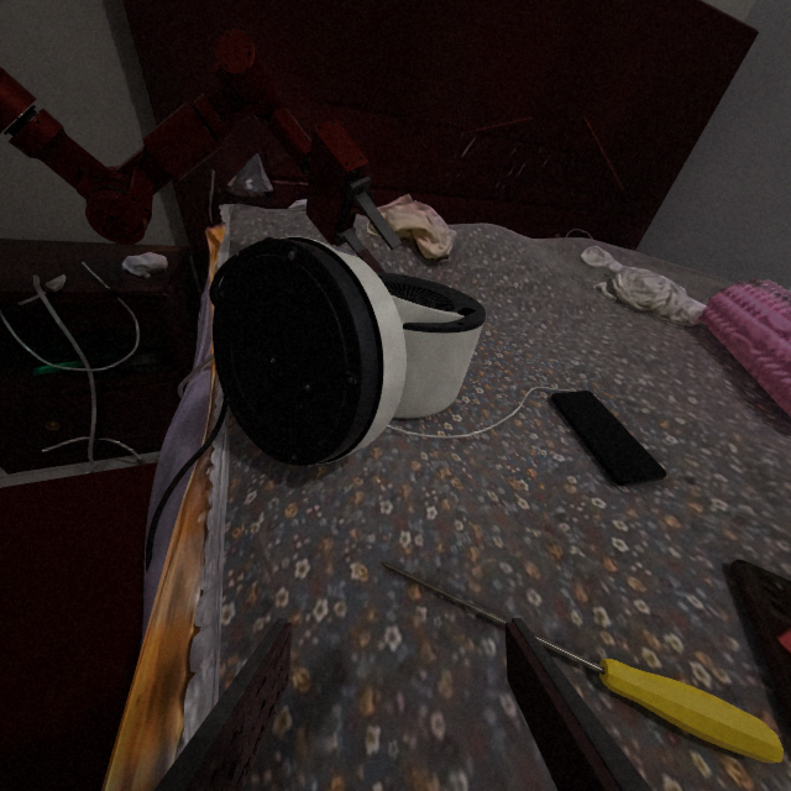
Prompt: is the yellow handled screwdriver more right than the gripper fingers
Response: yes

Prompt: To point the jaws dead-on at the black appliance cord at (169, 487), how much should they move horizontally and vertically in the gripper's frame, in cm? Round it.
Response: 25 left / 2 up

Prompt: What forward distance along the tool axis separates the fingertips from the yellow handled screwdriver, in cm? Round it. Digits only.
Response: 9

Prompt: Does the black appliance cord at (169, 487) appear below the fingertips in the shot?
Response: no

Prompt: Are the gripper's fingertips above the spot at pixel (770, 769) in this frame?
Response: yes

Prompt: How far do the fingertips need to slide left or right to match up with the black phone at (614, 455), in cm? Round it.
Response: 26 right

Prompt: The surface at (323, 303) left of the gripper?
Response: yes

